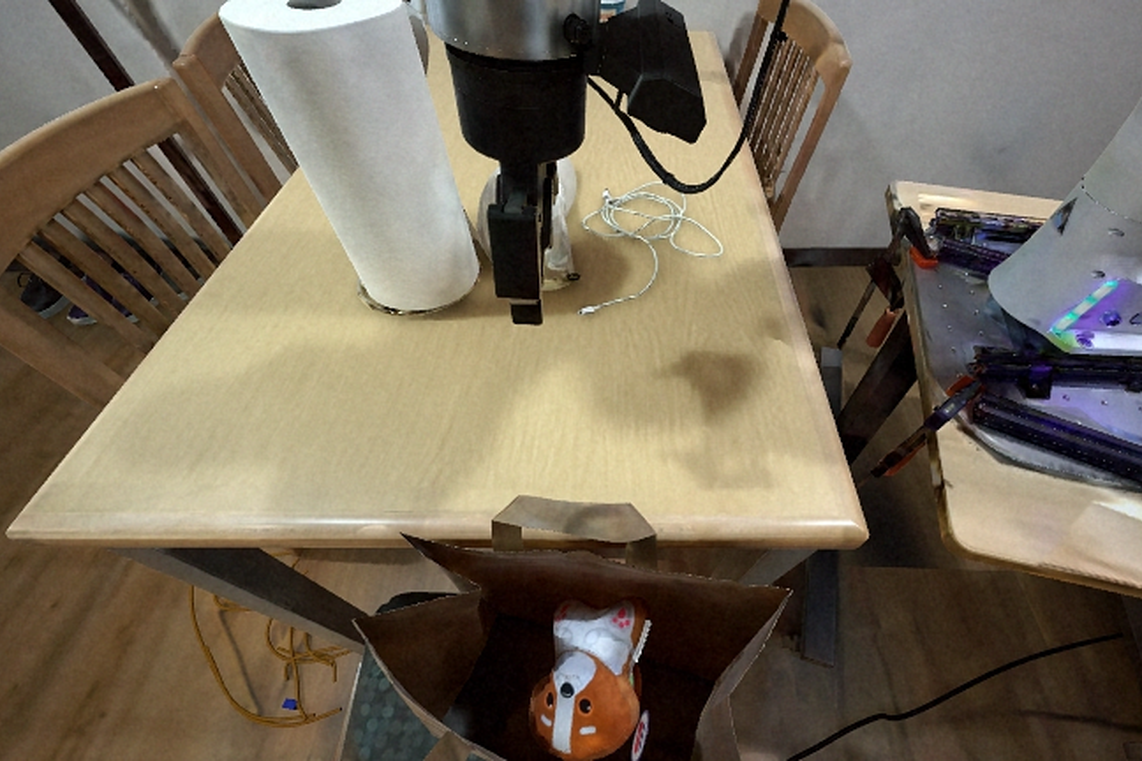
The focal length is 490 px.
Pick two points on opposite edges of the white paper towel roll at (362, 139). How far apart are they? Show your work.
Physical size ≈ 13.7 cm
Opposite edges: (303, 171), (433, 102)
Size in pixels = √((433 - 303)² + (171 - 102)²) = 147 px
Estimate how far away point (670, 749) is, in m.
0.583
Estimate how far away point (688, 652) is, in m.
0.580
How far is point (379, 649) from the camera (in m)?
0.372
